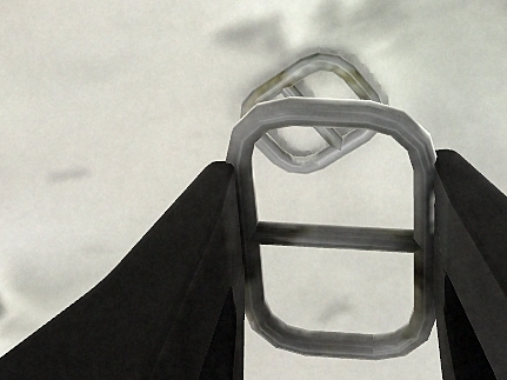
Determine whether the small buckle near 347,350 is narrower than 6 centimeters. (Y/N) Y
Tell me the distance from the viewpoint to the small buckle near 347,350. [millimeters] 121 millimeters
